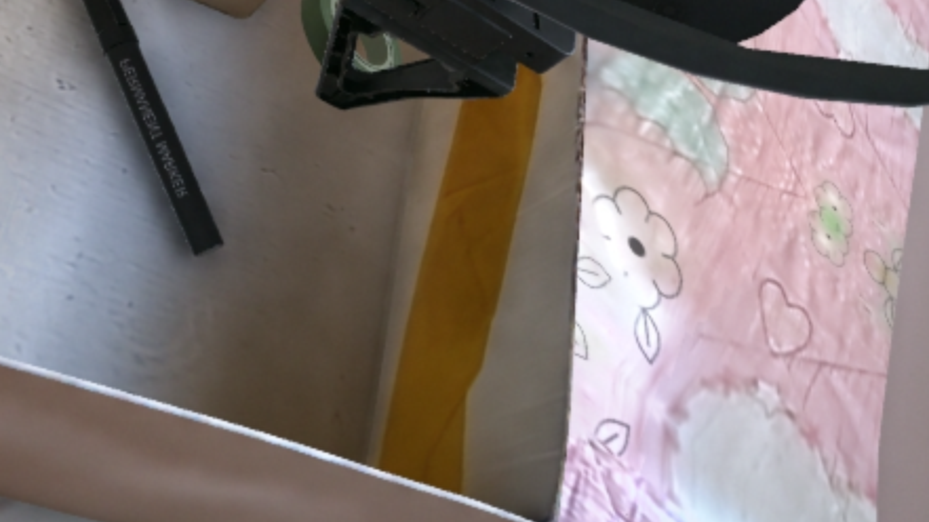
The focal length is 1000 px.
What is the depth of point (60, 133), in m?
0.392
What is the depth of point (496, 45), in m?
0.292
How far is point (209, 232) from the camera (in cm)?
40.0
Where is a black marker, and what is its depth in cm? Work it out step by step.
Pixel: (192, 226)
Opposite edges: (119, 44), (210, 252)
Size in pixels = √((210 − 119)² + (252 − 44)²) = 227 px
True size ≈ 9.2 cm
Distance = focal length × true size ÷ size in pixels = 1000 × 9.2 ÷ 227 = 40.5 cm
